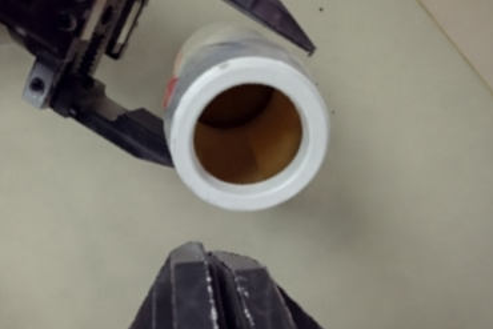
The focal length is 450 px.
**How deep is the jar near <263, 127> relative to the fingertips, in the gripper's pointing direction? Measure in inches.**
4.3 inches

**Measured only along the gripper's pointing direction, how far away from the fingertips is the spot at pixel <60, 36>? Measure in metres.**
0.077 metres

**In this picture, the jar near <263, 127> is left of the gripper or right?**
Right

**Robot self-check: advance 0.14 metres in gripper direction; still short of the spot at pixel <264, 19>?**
No

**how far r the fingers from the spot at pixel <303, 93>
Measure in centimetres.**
5.4 centimetres

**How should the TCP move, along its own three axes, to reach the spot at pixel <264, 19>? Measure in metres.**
0.027 metres right, 0.050 metres up, 0.077 metres forward

